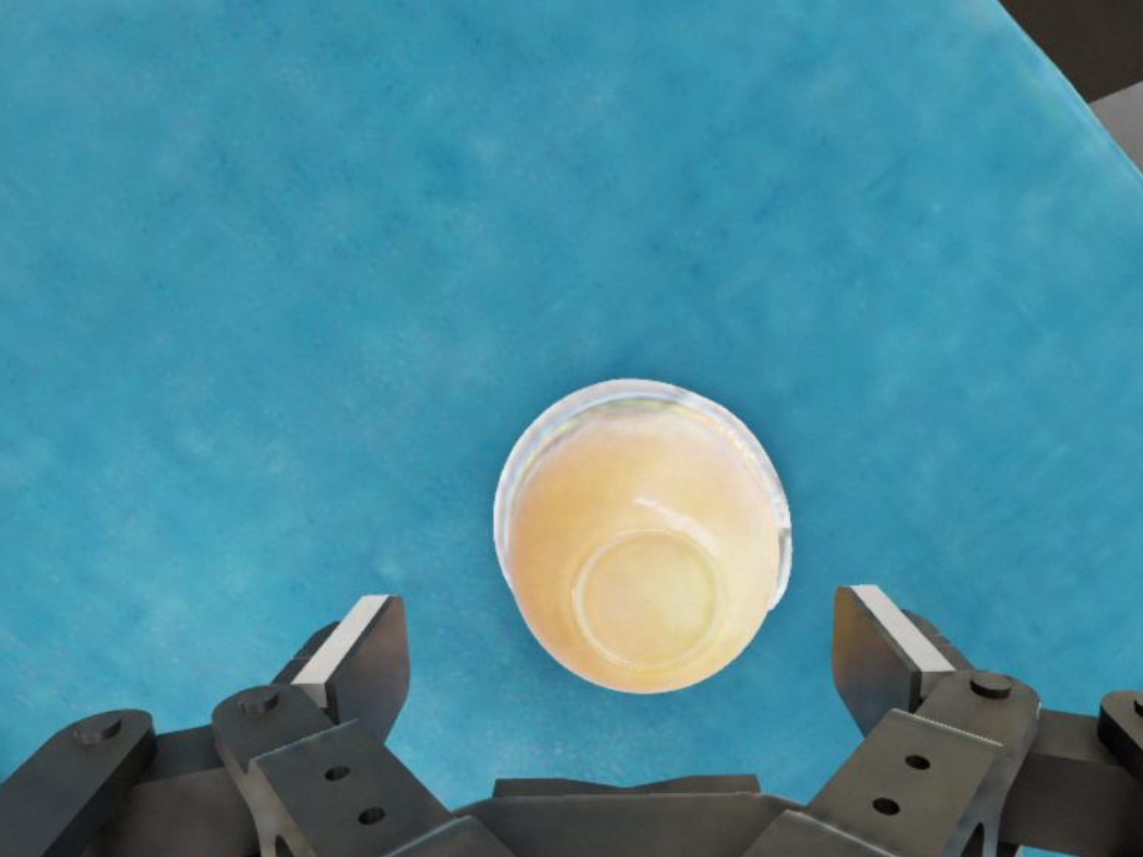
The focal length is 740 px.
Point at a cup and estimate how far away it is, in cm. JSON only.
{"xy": [641, 510], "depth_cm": 17.0}
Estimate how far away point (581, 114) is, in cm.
20.5
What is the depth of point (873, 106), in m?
0.20
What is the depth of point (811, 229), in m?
0.21
